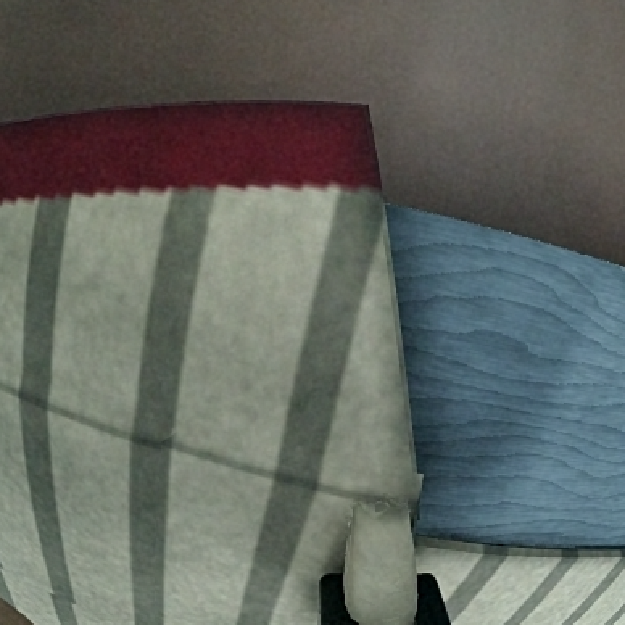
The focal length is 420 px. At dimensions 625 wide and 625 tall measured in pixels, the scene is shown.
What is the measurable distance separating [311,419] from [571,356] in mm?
53

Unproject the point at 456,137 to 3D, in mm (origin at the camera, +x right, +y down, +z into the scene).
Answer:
(55, -67, 147)

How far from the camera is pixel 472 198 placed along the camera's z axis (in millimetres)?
153

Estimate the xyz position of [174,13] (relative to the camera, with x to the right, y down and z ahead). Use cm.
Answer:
(-5.7, -12.0, 13.5)

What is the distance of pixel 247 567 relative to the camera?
0.08 metres

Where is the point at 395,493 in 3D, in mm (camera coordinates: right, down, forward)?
(15, 33, 71)

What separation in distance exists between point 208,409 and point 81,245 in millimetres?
36

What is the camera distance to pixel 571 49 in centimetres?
13.2

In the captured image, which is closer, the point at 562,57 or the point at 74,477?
the point at 74,477

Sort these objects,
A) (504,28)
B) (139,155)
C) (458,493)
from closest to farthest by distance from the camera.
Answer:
1. (139,155)
2. (458,493)
3. (504,28)

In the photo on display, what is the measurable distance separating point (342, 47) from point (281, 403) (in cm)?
13.6

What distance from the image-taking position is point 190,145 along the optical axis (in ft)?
0.20

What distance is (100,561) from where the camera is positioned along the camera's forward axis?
0.08m

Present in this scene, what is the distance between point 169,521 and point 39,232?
6.1 cm

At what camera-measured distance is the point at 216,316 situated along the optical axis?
6.7 centimetres

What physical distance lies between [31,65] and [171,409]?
0.587 ft

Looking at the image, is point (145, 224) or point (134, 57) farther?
point (134, 57)

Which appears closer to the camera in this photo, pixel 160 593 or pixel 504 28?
pixel 160 593

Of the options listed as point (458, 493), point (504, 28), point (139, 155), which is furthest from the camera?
point (504, 28)

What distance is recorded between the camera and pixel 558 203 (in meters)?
0.15

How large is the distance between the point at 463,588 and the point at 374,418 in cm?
6.1

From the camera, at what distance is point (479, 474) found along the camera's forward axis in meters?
0.08

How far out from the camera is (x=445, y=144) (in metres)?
0.15
